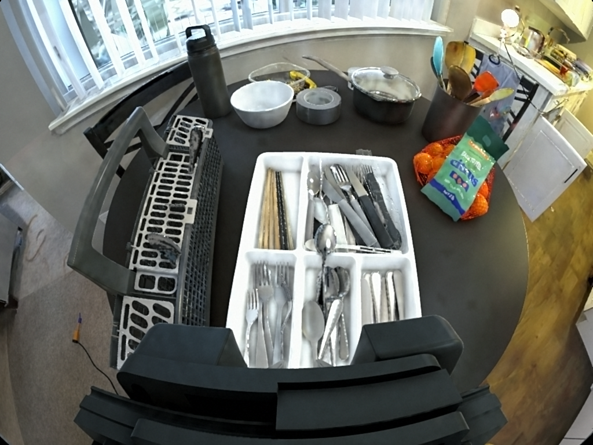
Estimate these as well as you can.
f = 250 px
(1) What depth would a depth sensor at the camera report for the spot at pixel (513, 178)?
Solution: 1254 millimeters.
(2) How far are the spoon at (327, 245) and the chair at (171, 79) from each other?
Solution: 733 millimeters.
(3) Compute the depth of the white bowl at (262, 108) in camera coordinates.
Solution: 674 millimeters.
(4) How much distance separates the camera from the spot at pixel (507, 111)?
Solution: 894 millimeters.
